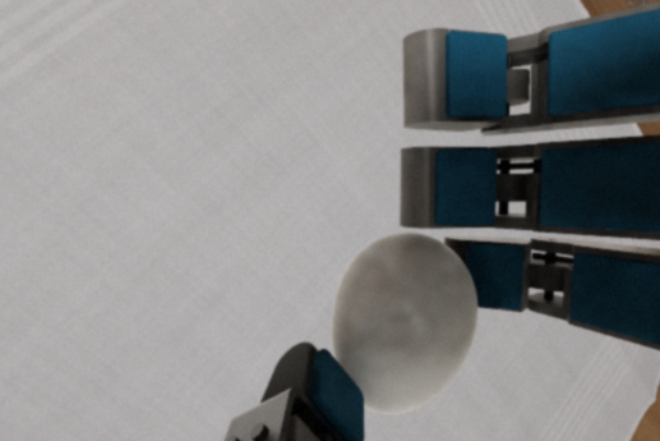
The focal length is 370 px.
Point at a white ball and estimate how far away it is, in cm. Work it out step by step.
Location: (409, 348)
Opposite edges: (404, 232), (404, 412)
Span in pixels = 412 - 232 = 180 px
Physical span ~ 5.4 cm
Distance from the camera = focal length * physical span / span in pixels = 370 * 5.4 / 180 = 11.1 cm
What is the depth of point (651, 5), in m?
0.089
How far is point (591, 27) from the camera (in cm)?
9.4
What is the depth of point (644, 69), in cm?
8.9
